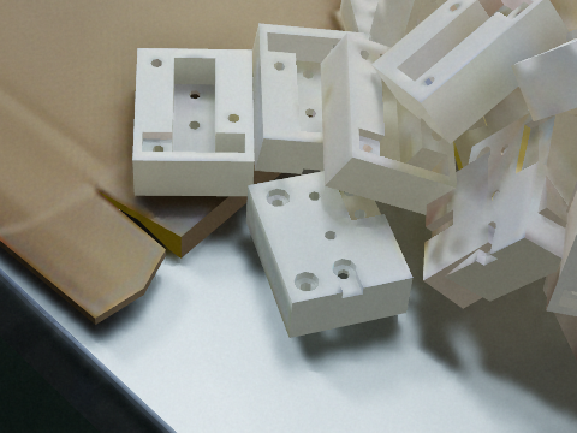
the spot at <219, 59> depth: 36.0cm
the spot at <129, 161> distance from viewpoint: 35.6cm
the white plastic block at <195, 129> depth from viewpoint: 36.2cm
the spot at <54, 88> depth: 36.9cm
